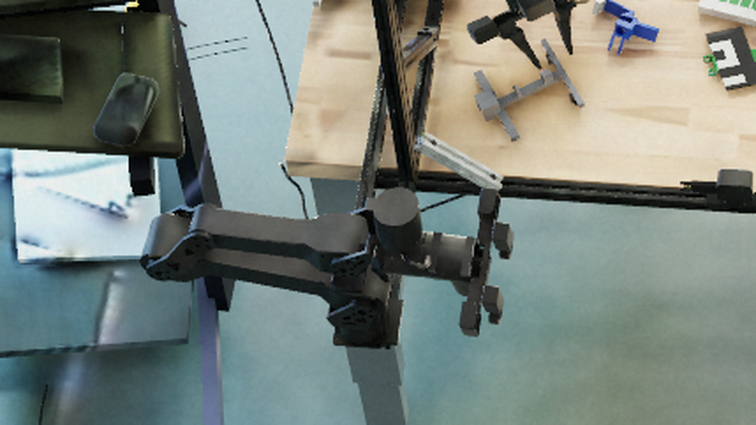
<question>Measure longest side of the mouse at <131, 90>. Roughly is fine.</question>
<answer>I make the mouse at <131, 90> about 0.1 metres.</answer>
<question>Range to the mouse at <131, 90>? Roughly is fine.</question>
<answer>I'd estimate 4.1 metres.</answer>
